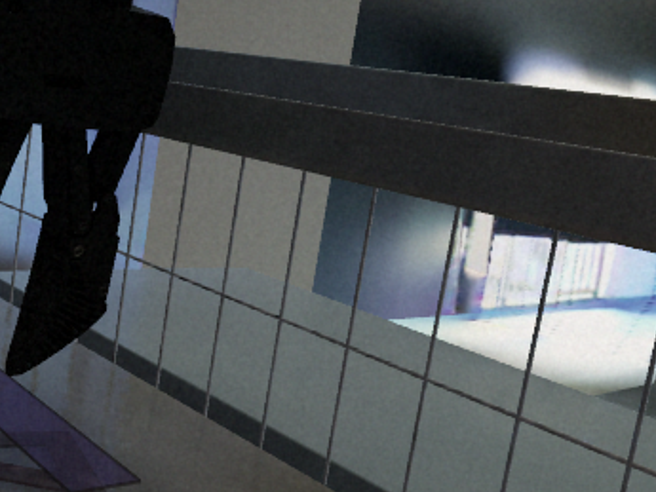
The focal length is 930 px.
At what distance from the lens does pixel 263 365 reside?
66.9 centimetres

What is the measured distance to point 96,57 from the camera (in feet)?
1.111

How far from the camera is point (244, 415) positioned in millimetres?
565

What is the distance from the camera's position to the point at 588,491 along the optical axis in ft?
1.781

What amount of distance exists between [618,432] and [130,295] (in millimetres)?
409

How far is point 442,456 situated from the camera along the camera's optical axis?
1.816 ft

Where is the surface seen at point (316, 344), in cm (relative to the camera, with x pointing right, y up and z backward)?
(-1.1, -8.0, -75.3)

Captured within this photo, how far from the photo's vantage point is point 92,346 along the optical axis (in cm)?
68.1

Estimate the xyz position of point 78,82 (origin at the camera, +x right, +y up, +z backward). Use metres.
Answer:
(-0.094, 0.062, -0.342)

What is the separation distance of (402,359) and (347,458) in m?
0.237

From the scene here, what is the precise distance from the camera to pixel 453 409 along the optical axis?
648mm

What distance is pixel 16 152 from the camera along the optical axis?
0.347 meters

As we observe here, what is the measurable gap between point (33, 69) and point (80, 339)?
1.315 feet
